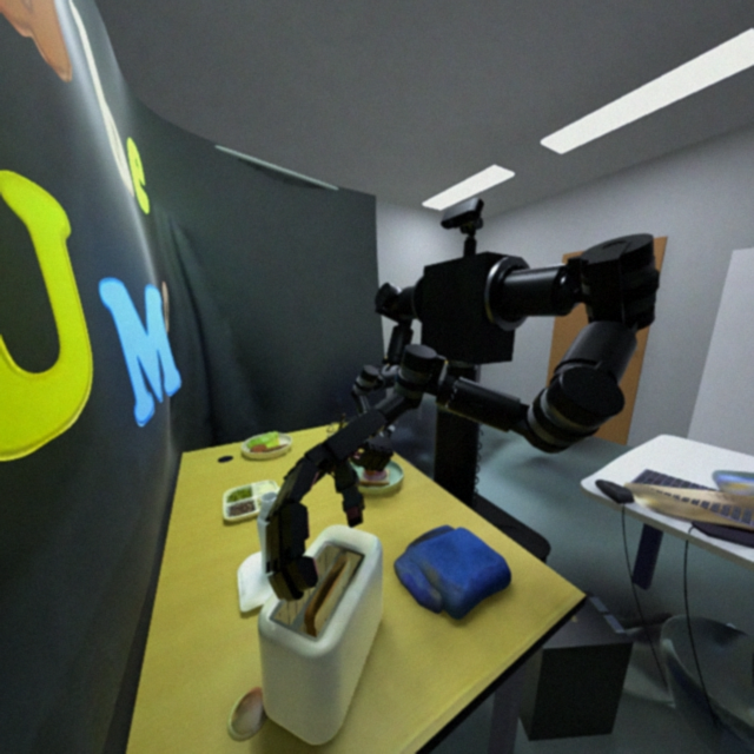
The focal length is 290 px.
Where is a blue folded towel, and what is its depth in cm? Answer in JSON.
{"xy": [449, 575], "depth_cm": 58.3}
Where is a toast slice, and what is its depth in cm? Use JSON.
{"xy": [326, 602], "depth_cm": 41.5}
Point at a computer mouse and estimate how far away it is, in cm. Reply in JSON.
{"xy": [620, 493], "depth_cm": 88.4}
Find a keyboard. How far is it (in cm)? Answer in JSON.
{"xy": [657, 477], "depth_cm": 99.9}
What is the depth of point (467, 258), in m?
0.905
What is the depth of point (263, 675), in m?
0.405
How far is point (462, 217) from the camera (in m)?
0.927
